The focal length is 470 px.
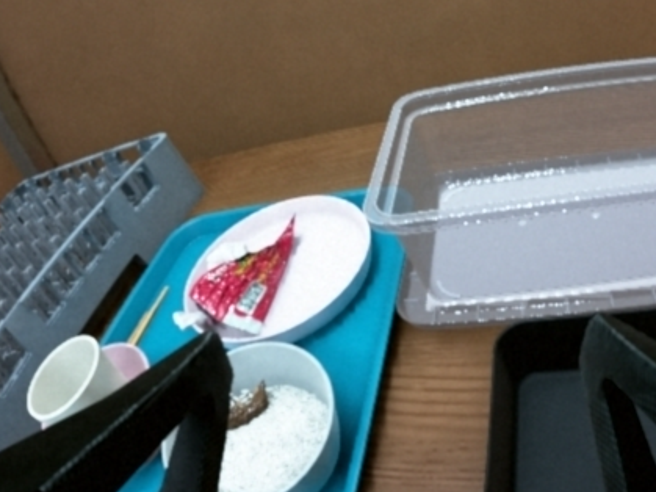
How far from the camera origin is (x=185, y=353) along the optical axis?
9.3 cm

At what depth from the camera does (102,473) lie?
58 mm

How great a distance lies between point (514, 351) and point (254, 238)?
314mm

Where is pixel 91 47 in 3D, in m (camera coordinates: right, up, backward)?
(-0.402, 0.321, -0.672)

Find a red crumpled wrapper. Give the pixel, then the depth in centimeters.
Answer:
(249, 303), 39.0 centimeters

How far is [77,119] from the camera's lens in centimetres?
78.8

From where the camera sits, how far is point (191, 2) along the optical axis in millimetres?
579

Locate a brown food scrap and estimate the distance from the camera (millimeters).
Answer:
[243,416], 281 millimeters

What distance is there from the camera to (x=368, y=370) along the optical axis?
323 millimetres

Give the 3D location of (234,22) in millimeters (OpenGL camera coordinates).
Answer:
(-135, 300, -585)

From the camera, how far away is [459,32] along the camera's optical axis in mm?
517

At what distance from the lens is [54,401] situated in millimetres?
313

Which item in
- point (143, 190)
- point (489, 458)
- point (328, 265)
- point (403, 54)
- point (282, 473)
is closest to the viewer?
point (489, 458)

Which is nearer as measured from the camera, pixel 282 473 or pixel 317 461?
pixel 317 461

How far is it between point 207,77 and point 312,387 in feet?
1.702

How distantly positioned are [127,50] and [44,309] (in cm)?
40.7

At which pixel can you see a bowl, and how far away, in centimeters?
[282, 369], 31.2 centimeters

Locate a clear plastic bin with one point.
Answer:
(509, 148)

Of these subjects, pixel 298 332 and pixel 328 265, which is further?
pixel 328 265

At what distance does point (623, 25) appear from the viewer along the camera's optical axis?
1.462ft

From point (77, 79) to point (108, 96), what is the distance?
0.077m
